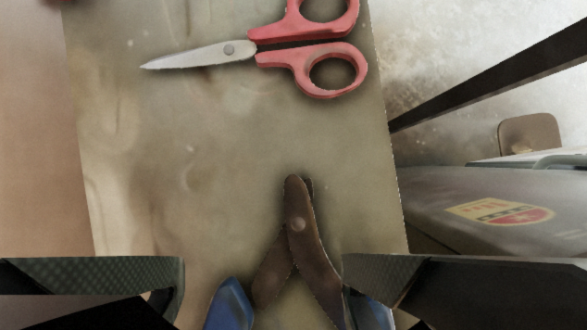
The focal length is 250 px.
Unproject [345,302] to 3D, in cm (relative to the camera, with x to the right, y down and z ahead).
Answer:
(1.6, 4.2, 7.7)

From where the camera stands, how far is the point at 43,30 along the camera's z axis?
0.139 meters

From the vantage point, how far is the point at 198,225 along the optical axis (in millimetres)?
147

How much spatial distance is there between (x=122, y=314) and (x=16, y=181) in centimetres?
15.6

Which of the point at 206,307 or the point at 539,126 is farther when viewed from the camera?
the point at 539,126

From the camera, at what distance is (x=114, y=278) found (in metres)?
0.052

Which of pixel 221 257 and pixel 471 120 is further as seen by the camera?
pixel 471 120

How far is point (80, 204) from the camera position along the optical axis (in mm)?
145

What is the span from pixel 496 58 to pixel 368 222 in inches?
73.50

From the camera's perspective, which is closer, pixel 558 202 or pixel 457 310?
pixel 457 310

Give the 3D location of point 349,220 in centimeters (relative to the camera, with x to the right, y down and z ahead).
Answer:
(3.2, 3.2, 14.3)

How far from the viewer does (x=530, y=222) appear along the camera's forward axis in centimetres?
31.1

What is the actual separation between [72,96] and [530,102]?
6.632ft

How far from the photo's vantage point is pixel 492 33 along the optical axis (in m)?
1.468

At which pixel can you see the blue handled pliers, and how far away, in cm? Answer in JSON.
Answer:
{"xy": [308, 251], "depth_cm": 13.4}

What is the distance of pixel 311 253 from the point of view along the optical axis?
13.4 centimetres

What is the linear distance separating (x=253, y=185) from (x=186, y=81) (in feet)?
0.240

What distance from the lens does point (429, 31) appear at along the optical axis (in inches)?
58.37

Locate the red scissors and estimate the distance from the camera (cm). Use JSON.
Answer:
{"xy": [204, 56], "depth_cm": 14.2}
